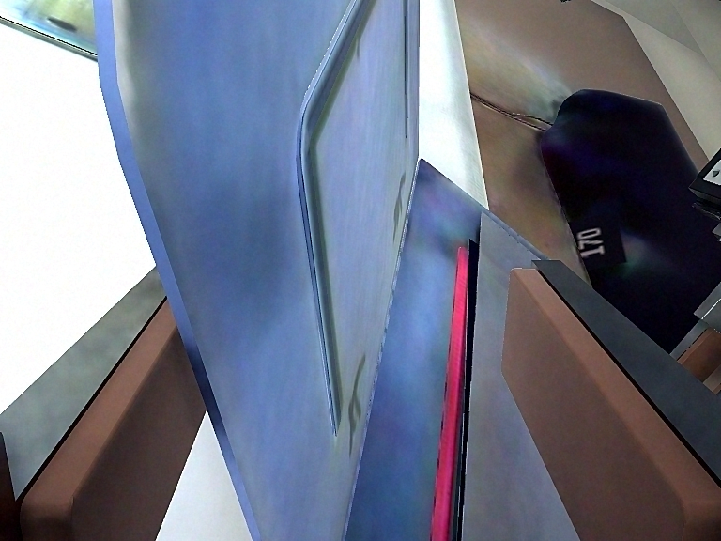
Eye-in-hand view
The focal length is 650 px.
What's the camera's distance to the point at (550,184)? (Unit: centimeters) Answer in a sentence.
The range from the camera to the point at (550,184) is 188.7 cm.
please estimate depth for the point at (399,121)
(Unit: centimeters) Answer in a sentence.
Measured from the camera, the point at (399,121) is 20.6 cm away.
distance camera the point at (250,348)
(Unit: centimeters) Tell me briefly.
The depth at the point at (250,348) is 7.8 cm.
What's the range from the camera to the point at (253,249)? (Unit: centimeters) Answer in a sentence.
The point at (253,249) lies at roughly 7.6 cm from the camera.
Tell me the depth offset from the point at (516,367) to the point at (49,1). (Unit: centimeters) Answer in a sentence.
The depth offset of the point at (49,1) relative to the point at (516,367) is 17.3 cm.
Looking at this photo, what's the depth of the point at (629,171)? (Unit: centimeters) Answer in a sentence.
The camera is separated from the point at (629,171) by 183.2 cm.
